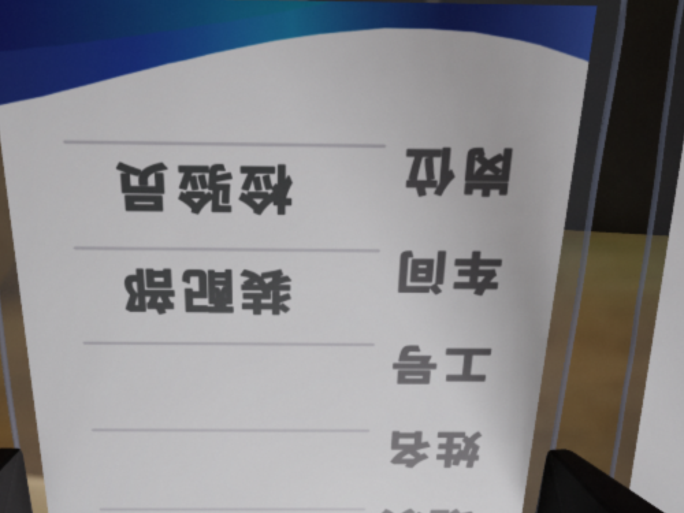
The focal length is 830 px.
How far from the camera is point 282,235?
0.319ft

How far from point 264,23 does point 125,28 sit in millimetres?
15

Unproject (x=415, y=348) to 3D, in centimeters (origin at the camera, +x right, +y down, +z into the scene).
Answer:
(0.9, 1.1, 10.4)

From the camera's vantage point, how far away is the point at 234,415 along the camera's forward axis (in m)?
0.107

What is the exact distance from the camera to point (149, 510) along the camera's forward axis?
0.112m

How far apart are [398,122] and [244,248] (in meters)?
0.023

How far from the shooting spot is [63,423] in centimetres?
10.6

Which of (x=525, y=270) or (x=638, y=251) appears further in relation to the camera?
(x=638, y=251)

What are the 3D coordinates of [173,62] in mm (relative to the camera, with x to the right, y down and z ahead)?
(-18, -21, 88)

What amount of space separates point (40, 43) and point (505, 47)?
49 mm

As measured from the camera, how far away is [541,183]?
96 millimetres

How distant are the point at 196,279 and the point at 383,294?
0.023 m

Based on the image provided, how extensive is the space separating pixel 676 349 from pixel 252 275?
6.3 centimetres

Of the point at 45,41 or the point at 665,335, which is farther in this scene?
the point at 665,335

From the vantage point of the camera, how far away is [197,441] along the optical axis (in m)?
0.108

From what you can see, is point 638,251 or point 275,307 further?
point 638,251

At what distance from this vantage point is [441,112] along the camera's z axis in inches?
3.64

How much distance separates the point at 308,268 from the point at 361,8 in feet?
0.100

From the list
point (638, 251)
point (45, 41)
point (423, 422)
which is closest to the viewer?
point (45, 41)

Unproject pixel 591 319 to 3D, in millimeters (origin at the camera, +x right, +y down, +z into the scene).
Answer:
(73, 18, 246)

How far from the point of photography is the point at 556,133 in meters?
0.094

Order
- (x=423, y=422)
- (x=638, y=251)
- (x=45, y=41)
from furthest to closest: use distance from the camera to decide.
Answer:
(x=638, y=251) > (x=423, y=422) > (x=45, y=41)

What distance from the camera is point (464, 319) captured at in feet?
0.338
